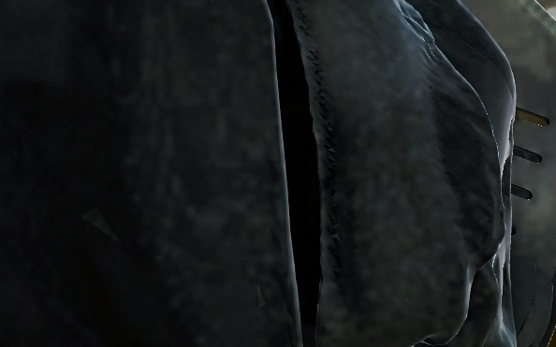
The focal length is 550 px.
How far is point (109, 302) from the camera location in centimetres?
13.1

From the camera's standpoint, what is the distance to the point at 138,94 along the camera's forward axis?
0.450ft

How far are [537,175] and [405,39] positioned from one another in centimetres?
19.3

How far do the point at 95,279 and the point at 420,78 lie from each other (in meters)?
0.113

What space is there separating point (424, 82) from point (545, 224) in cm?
18.0

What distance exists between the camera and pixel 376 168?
141 millimetres

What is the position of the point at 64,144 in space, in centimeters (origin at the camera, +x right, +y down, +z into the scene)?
(-5.6, -0.8, 14.5)

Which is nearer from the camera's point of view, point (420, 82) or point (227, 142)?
point (227, 142)

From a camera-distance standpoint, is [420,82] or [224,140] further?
[420,82]

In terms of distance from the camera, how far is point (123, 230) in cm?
12.9

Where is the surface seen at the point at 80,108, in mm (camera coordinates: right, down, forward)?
(-51, -17, 144)

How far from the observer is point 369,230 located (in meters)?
0.133

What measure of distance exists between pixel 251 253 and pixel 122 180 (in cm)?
3.6

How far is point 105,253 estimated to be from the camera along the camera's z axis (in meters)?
0.132

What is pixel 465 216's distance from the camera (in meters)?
0.150

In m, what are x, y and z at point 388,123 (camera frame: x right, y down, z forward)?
(0.030, -0.014, 0.149)

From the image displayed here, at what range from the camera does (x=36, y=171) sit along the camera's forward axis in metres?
0.147

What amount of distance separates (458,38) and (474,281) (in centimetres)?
12.4

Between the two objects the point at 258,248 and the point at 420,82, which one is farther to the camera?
the point at 420,82

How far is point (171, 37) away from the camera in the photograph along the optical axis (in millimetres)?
145
